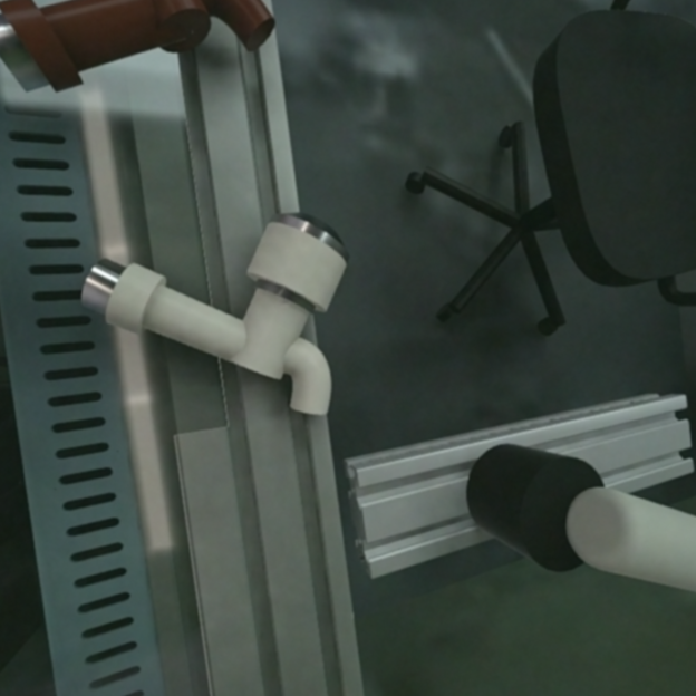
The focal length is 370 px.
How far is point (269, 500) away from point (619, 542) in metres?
0.157

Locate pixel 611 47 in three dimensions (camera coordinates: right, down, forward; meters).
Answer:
(0.462, -0.522, 0.661)

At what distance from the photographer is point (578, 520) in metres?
0.160

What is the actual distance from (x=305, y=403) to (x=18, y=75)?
159 mm

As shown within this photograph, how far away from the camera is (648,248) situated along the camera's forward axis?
0.647 m

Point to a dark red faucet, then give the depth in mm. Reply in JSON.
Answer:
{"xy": [70, 42], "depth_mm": 154}

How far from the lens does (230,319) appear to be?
0.527ft

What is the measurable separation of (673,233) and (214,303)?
848 mm

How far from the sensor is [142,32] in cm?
16.3

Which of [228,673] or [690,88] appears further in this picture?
[690,88]

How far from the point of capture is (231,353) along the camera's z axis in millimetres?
159

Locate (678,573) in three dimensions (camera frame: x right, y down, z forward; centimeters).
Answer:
(14.5, 9.9, 14.3)

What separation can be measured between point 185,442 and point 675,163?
94.4 centimetres

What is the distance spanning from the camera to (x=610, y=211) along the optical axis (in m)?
0.629

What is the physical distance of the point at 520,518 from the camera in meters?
0.160

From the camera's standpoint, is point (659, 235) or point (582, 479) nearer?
point (582, 479)

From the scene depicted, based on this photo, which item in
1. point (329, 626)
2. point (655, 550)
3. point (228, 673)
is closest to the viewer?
point (655, 550)

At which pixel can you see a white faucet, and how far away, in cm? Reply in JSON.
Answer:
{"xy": [288, 267], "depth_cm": 15.4}

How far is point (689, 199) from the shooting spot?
0.687 m
